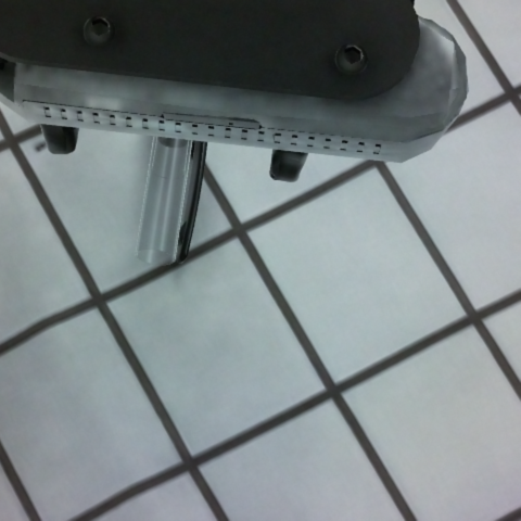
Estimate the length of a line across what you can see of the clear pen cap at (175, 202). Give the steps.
Real span ≈ 1.3 cm
Endpoints: (144, 197), (198, 206)
Span in the image = sqrt((198 - 144)^2 + (206 - 197)^2) = 55 px
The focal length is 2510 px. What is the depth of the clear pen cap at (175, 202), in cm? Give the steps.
Distance = focal length * real span / span in the image = 2510 * 1.3 / 55 = 59.3 cm
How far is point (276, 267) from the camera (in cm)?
61.2
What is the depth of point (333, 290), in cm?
60.9
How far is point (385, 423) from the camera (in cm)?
59.7
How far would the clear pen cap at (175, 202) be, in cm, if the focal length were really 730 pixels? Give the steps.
Distance = focal length * real span / span in the image = 730 * 1.3 / 55 = 17.3 cm
